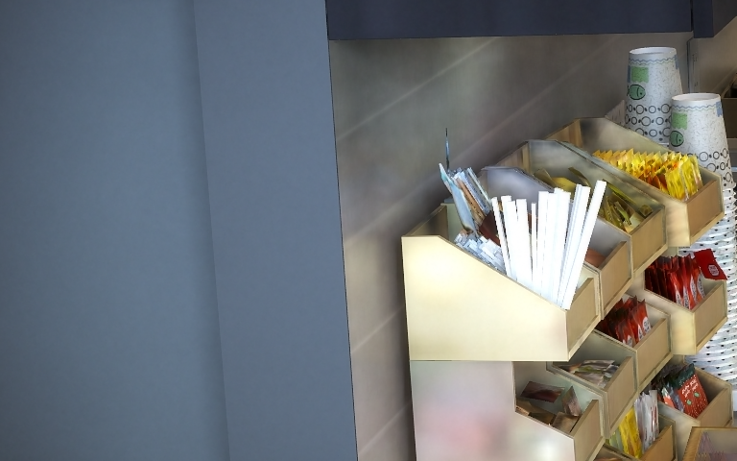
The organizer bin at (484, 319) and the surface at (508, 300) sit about 0.03m from each other.
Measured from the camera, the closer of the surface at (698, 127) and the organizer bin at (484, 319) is the organizer bin at (484, 319).
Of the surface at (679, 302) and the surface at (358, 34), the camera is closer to the surface at (358, 34).
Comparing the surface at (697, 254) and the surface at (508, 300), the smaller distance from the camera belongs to the surface at (508, 300).
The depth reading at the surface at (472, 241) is 2.75m.
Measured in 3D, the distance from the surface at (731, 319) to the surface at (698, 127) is 0.25m.
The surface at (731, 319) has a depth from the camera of 3.41m.
